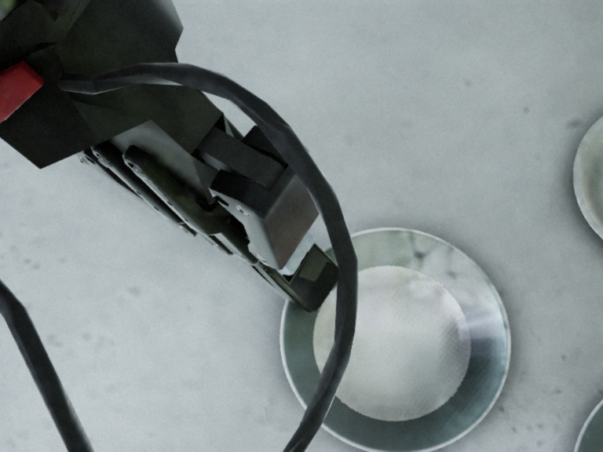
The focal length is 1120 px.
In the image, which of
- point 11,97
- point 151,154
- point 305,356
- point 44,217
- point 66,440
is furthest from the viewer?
point 44,217

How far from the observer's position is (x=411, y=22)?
491 mm

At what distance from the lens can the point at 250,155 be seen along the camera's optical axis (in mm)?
348

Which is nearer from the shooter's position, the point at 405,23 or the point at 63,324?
the point at 63,324

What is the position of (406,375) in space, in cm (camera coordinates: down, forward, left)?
(6.0, 44.7, -4.2)

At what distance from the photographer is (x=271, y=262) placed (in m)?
0.388

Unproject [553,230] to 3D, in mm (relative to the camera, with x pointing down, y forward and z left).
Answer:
(2, 469, -105)

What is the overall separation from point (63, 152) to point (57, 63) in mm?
34

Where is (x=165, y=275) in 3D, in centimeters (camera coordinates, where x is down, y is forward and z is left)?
(2.1, 46.6, 5.7)

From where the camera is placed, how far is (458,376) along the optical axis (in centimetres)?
44.5

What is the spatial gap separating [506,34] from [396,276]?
121 mm

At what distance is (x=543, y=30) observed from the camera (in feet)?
1.608

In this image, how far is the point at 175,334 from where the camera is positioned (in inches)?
18.10

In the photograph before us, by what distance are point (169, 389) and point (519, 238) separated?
158 millimetres

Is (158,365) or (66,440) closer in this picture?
(66,440)

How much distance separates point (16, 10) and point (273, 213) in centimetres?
9.8

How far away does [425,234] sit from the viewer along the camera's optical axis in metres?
0.445

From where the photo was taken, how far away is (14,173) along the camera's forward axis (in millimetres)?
476

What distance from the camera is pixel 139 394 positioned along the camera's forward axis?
45.4 centimetres

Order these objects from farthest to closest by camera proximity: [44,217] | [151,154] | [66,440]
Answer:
[44,217]
[151,154]
[66,440]

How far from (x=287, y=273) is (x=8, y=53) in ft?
0.453

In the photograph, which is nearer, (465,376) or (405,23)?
(465,376)

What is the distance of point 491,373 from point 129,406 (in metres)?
0.146
